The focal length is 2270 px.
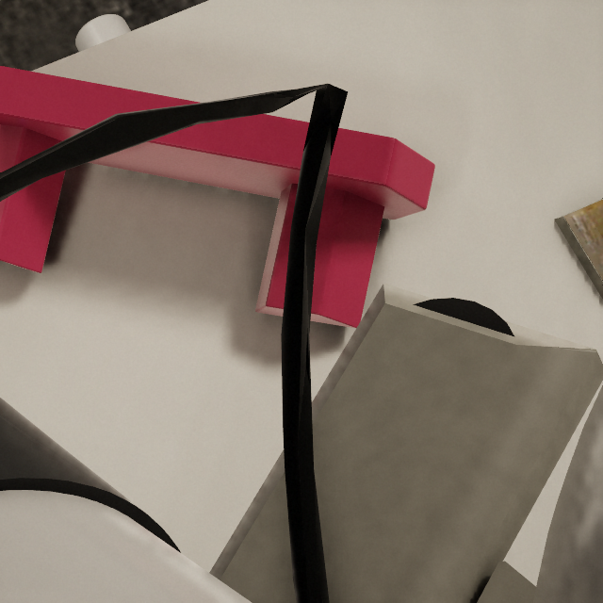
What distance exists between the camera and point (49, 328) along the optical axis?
0.681 m

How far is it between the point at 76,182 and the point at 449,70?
0.124 meters

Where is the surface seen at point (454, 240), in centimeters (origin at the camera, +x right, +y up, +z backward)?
(4.7, 1.9, -69.4)

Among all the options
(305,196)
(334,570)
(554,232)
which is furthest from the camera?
(554,232)

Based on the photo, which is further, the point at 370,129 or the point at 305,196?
the point at 370,129

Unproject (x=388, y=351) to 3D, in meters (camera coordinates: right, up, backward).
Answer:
(0.015, -0.008, -0.381)

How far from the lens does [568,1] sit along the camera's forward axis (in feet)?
2.412

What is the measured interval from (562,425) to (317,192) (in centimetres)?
7.4

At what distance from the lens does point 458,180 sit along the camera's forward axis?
2.309 feet

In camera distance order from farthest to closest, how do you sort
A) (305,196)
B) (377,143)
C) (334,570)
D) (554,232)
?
(554,232) → (377,143) → (334,570) → (305,196)

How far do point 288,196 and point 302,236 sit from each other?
1.138 feet

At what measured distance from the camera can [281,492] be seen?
37.2 cm

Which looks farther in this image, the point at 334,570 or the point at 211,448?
the point at 211,448

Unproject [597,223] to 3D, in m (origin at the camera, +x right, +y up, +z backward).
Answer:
(0.090, 0.024, -0.692)

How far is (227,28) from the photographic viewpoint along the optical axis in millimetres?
732

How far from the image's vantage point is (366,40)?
0.729 metres

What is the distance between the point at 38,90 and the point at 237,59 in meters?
0.086

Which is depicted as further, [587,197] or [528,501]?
[587,197]

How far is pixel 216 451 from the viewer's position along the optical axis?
66.1 centimetres

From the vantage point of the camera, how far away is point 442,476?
0.364 m

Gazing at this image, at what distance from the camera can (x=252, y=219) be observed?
698mm

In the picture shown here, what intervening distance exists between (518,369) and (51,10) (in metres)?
1.306

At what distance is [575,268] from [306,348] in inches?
14.25
